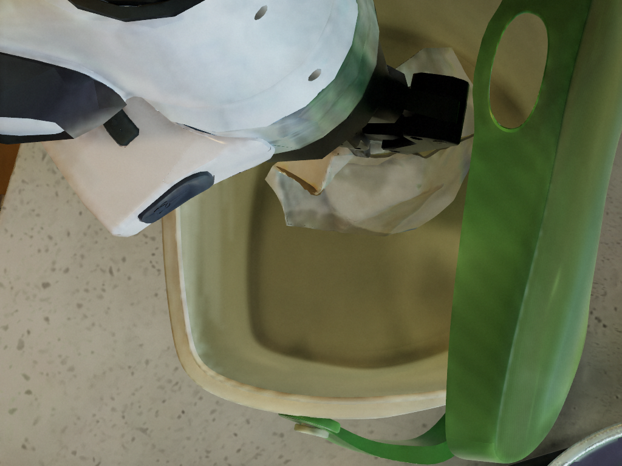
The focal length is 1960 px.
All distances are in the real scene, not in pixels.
Prompt: How far do you reckon the spot at pixel [603, 187] is from the spot at pixel [269, 290]? No need to be exact.
Response: 34 centimetres

Prompt: The spot at pixel [1, 377] is how far from the spot at pixel [199, 139]? No need to be exact.
Response: 47 centimetres

Prompt: what is distance between the spot at pixel [509, 207] and the spot at pixel [70, 211]
No need to be exact.
Response: 49 centimetres

Prompt: what is distance of the spot at pixel [199, 139] to the camera
No need to be exact.
Response: 69 centimetres

Prompt: Is the spot at pixel [603, 187] nearer than 200 centimetres to the camera or not? True or false?
Response: True

Prompt: Depth estimate for the spot at pixel [269, 290], please. No need to be exact.
Response: 112 centimetres

